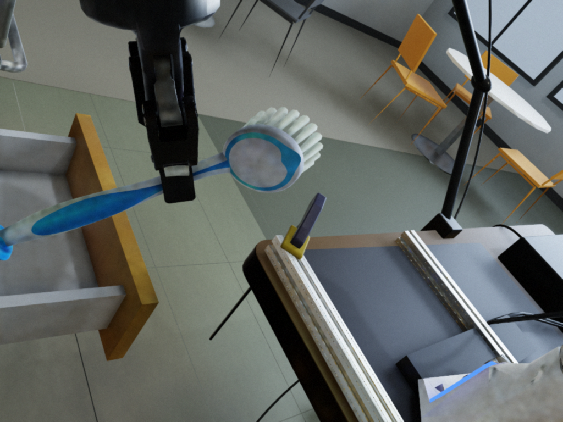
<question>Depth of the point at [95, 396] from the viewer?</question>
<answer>Approximately 117.7 cm.</answer>
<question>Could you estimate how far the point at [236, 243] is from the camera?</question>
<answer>Approximately 187.4 cm.</answer>
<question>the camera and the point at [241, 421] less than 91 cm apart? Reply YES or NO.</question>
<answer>NO.</answer>
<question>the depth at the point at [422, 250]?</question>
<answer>Approximately 66.7 cm.</answer>
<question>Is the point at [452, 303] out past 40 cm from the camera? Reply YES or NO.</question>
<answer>YES.</answer>
